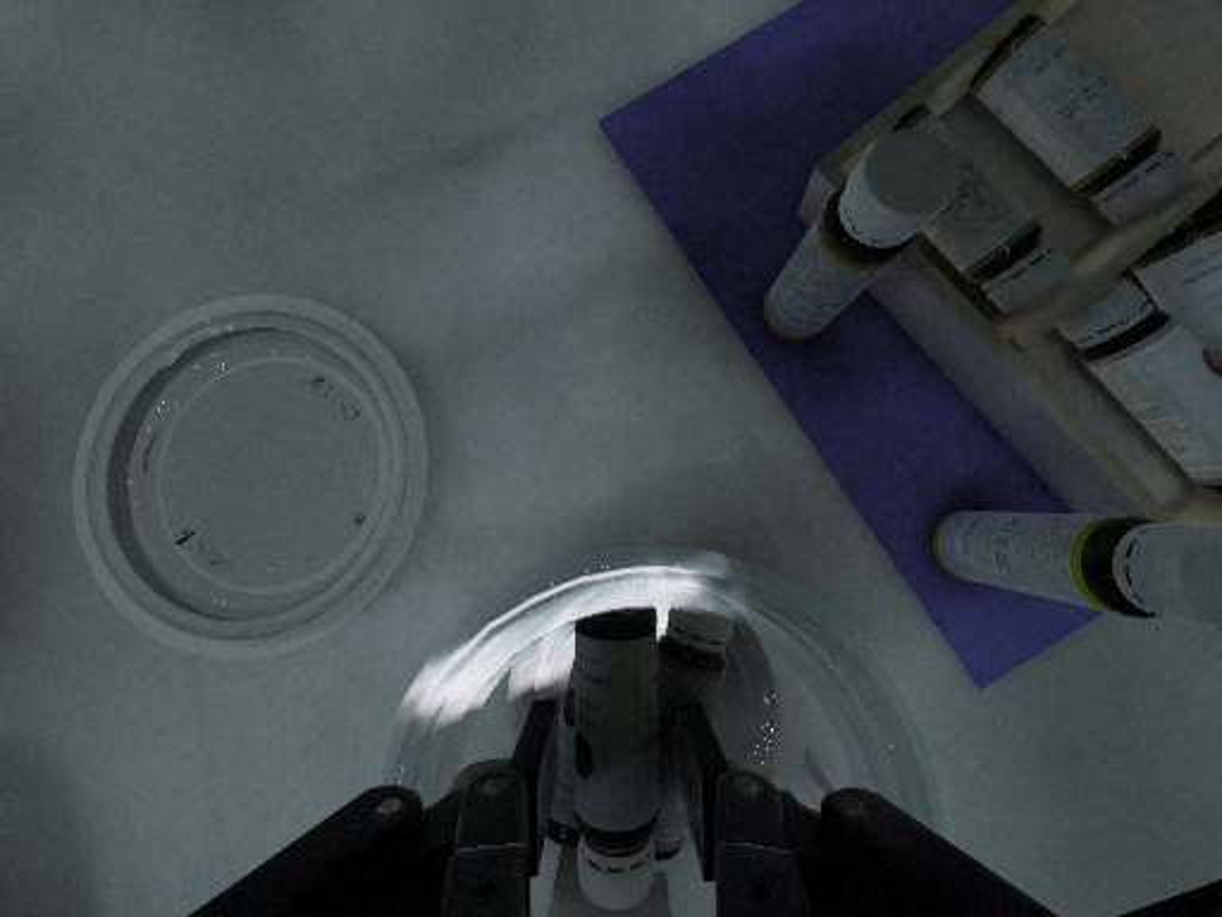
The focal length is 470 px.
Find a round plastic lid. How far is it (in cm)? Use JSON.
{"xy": [318, 440], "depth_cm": 18.3}
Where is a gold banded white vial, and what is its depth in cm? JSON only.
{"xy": [1027, 82], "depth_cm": 16.6}
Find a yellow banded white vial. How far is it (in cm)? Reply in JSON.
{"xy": [1048, 564], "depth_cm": 12.2}
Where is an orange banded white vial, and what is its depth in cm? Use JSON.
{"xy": [850, 268], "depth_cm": 12.5}
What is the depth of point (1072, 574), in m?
0.116
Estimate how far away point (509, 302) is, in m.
0.189
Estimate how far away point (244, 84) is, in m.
0.203
